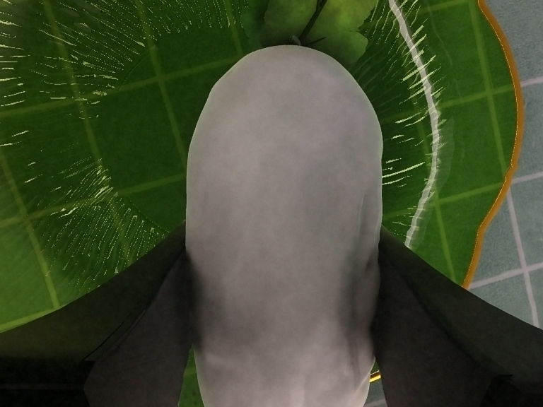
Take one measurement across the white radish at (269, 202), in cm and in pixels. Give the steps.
Real size ≈ 4.8 cm
Edge pixels: (186, 202), (382, 204)
Size in the image = √((382 - 186)² + (204 - 202)²) = 196 px
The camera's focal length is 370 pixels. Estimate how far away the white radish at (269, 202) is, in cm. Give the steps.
Depth = focal length · real size / size in the image = 370 · 4.8 / 196 = 9.1 cm
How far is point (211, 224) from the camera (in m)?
0.089
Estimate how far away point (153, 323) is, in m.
0.075
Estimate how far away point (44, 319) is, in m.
0.065
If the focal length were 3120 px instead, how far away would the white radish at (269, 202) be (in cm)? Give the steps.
Depth = focal length · real size / size in the image = 3120 · 4.8 / 196 = 76.4 cm
